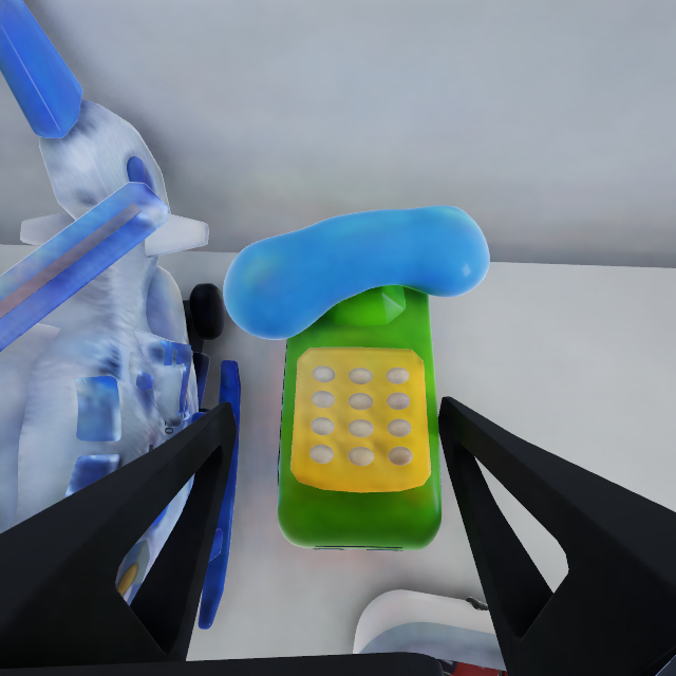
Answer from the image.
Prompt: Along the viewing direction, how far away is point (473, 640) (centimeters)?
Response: Its depth is about 9.4 cm.

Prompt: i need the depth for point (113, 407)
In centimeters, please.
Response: 8.8 cm, roughly.

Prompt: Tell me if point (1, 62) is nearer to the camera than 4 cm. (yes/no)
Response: No

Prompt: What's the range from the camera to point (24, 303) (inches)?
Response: Around 2.6 in.

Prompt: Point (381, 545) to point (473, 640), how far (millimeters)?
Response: Just about 37 mm.

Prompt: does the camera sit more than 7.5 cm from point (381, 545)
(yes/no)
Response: Yes

